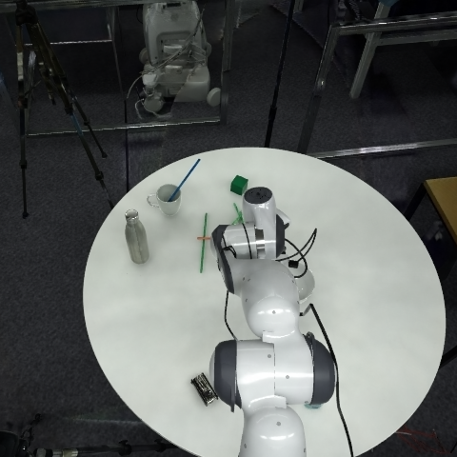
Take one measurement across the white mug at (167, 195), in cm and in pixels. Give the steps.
Physical size ≈ 10.3 cm
Edges: (160, 207), (175, 184)
Size in the image = √((175 − 160)² + (207 − 184)²) = 27 px
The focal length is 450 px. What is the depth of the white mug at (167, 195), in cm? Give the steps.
Distance from the camera = focal length × physical size / size in the image = 450 × 10.3 / 27 = 171.7 cm
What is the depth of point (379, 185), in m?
2.687
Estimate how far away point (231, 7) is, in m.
2.353
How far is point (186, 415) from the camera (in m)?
1.273
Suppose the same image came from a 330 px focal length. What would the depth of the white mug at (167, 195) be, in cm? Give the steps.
Distance from the camera = focal length × physical size / size in the image = 330 × 10.3 / 27 = 125.9 cm
